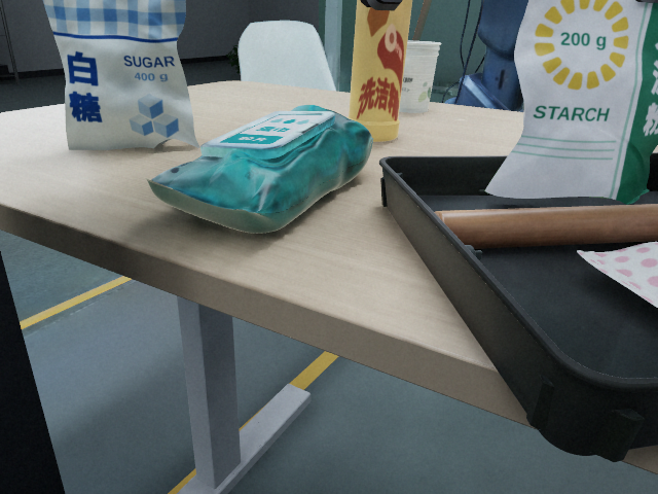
How much farther than the wooden rolling pin at 578,232 is pixel 96,79 from the camera?
Options: 0.174 meters | 0.105 meters
Answer: 0.174 meters
How much farther than the teal wet wipes pack at 295,169 is pixel 148,13 from the camera?
Options: 0.205 meters | 0.049 meters | 0.079 meters | 0.128 meters
Answer: 0.128 meters
How much farther than pixel 47,482 is pixel 298,128 from the camera?
Options: 0.065 meters | 0.020 meters | 0.036 meters | 0.116 meters
Answer: 0.116 meters
distance from camera to pixel 463,227?
Options: 0.150 meters | 0.308 meters | 0.073 meters | 0.035 meters
Answer: 0.308 meters
